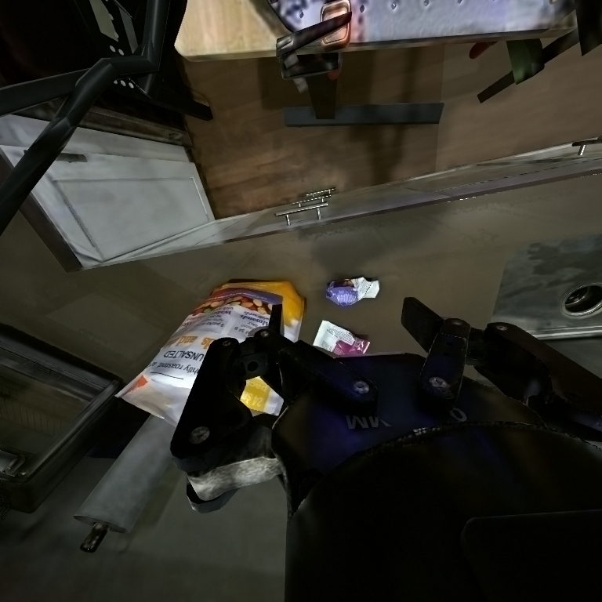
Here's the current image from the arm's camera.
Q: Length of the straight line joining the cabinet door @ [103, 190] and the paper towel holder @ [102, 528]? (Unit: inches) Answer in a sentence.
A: The Euclidean distance from the cabinet door @ [103, 190] to the paper towel holder @ [102, 528] measures 33.9 inches.
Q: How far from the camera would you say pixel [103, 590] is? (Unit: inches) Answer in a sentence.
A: In camera coordinates, pixel [103, 590] has a depth of 19.6 inches.
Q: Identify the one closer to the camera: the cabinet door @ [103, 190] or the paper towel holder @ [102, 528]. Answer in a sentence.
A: Of the cabinet door @ [103, 190] and the paper towel holder @ [102, 528], the lower depth value goes to the paper towel holder.
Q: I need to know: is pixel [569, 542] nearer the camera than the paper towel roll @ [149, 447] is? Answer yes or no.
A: yes
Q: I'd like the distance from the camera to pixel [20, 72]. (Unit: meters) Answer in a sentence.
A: The distance from the camera to pixel [20, 72] is 0.521 meters.
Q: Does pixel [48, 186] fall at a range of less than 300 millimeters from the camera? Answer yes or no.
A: no
